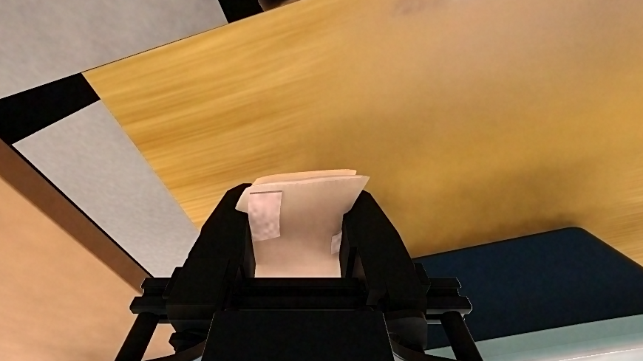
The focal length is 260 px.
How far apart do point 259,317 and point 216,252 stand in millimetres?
46

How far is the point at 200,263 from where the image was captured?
0.075 metres

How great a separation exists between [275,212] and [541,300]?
0.575ft

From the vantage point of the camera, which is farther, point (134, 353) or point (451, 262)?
point (451, 262)

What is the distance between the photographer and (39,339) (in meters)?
0.289

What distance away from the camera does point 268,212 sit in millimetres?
90

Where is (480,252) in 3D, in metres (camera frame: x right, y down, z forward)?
(0.116, 0.053, 0.202)

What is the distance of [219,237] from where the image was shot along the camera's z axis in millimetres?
83

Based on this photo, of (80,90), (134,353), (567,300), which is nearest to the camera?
(134,353)

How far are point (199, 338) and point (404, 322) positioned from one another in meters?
0.054

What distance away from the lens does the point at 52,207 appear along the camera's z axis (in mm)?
193

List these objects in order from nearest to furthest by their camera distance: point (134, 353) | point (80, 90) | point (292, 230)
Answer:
point (134, 353)
point (292, 230)
point (80, 90)

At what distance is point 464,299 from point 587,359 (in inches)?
4.13

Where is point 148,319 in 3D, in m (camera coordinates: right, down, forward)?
(-0.051, 0.040, 0.072)

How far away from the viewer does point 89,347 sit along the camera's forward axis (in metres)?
0.309

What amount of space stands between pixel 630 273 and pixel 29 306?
0.503 meters

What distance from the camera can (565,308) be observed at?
16.0cm

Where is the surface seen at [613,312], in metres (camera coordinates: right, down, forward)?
(0.156, 0.071, 0.154)

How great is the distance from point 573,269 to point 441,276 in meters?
0.077

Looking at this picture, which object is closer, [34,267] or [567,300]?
[567,300]

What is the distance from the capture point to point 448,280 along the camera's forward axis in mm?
86

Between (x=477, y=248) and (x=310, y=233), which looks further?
(x=477, y=248)

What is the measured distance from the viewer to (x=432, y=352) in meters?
0.138
